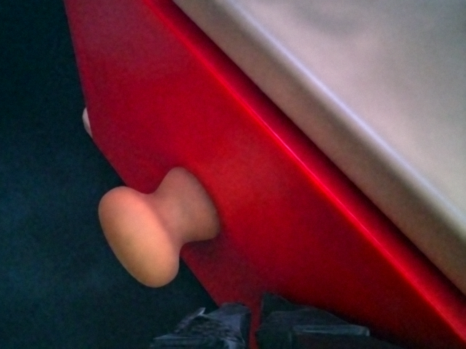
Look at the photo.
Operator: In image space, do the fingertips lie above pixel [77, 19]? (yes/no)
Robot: no
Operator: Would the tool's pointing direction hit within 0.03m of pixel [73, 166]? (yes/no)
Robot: no
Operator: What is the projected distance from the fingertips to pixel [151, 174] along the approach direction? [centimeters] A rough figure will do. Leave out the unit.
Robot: 4
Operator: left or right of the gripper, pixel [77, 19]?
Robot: left
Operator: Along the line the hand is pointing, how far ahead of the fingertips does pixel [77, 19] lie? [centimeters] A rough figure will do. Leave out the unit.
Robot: 4
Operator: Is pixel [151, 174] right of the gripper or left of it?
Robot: left
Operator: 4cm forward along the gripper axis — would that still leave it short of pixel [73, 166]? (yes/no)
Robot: yes
